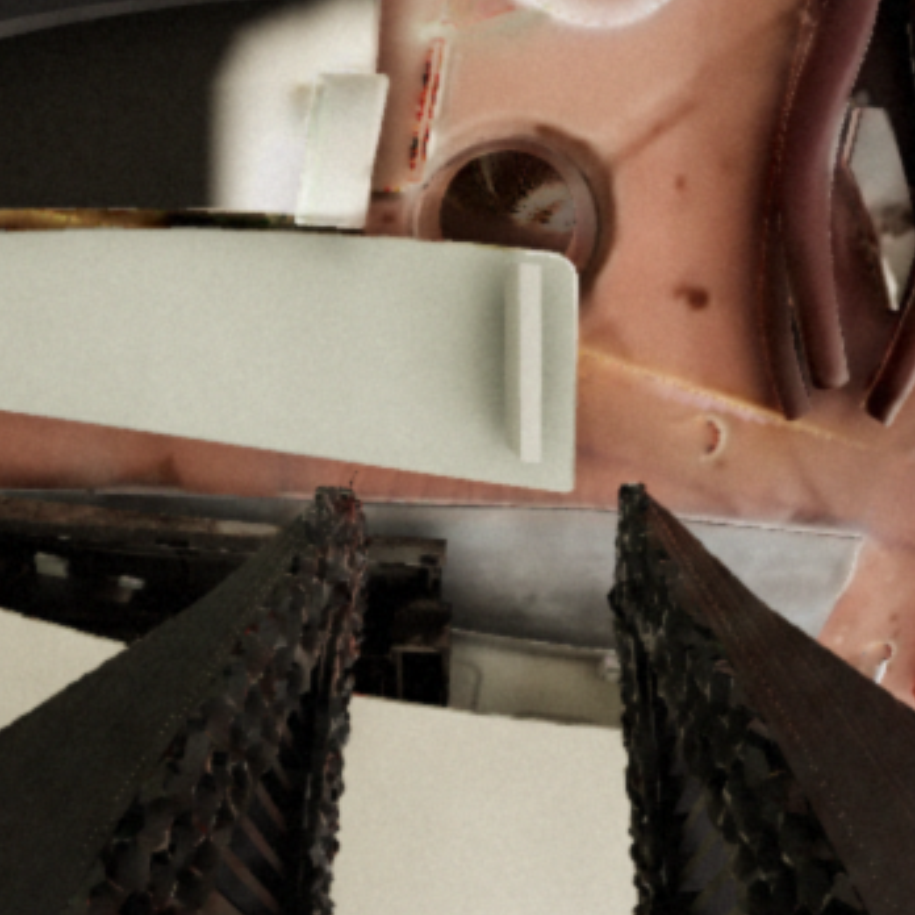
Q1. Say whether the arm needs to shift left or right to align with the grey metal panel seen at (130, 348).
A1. Left.

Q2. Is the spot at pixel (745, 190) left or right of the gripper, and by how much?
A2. Right by 5.5 cm.

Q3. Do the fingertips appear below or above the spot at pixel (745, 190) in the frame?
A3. Below.

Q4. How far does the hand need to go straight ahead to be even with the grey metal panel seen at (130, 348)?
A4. 5.9 cm.

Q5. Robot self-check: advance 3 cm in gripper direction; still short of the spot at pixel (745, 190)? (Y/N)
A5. Y.

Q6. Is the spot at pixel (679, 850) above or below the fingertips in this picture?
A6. Below.

